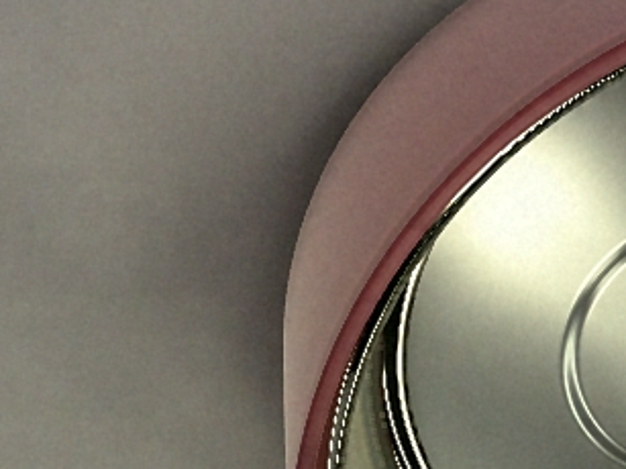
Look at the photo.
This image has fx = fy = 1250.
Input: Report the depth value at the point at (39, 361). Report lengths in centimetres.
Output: 22.0 centimetres
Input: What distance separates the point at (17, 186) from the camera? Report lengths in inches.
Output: 8.3 inches
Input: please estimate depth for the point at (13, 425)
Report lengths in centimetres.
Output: 22.3 centimetres
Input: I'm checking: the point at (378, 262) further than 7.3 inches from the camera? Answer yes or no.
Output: No
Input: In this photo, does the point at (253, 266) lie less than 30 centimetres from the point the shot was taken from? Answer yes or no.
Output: Yes
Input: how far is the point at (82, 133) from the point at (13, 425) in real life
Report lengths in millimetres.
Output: 56 millimetres
